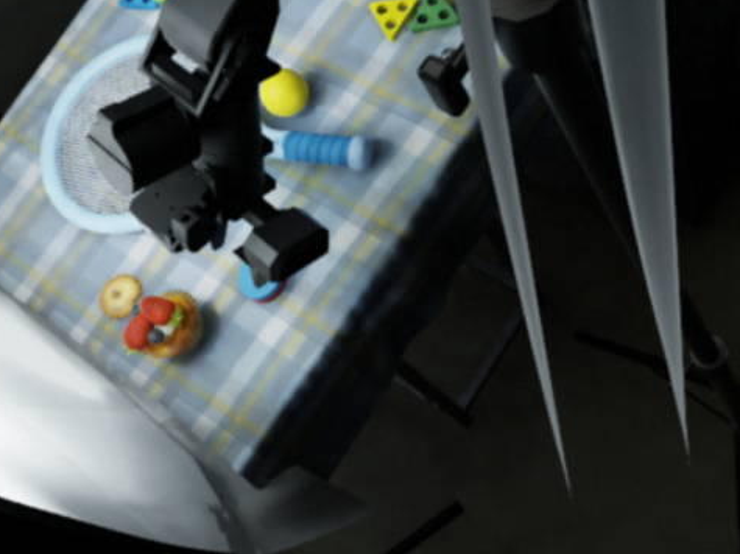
Query: How far back from the lens is the spot at pixel (613, 408) (m)?
Result: 1.57
Query: depth from camera for the green triangle at pixel (443, 7)
(Unit: m)
Result: 1.01
Query: Depth to the small tan cookie at pixel (120, 293), please. (Unit: m)
Result: 1.03
Query: Find the distance between the yellow triangle at pixel (394, 11) and the camera. (Unit: m)
Result: 1.02
Query: Where along the depth axis is the yellow ball at pixel (278, 92), counting from the camera (m)?
Result: 1.00
Query: From where this photo was taken, how far away is the blue racket at pixel (58, 120) (m)?
Result: 1.12
Query: Compute the depth of the strawberry cupcake at pixel (169, 336) in camera coordinates. (Unit: m)
Result: 0.94
Query: Using depth, how far is the small tan cookie at pixel (120, 293) from the green triangle at pixel (443, 7) (m)?
Result: 0.43
